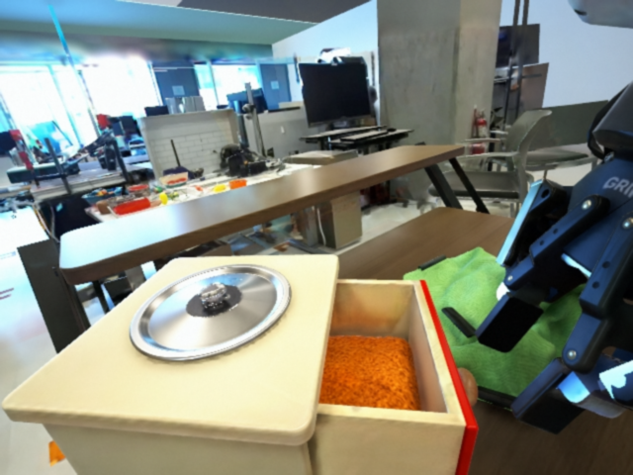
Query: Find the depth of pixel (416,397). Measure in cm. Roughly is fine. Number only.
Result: 19
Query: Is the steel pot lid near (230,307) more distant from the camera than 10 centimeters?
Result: yes
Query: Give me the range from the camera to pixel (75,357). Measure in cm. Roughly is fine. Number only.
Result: 16
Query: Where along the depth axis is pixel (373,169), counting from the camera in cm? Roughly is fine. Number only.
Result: 46
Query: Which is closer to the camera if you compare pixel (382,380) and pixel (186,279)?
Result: pixel (382,380)
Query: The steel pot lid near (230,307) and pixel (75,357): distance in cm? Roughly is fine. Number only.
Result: 8
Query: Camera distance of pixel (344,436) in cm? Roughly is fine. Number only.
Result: 14
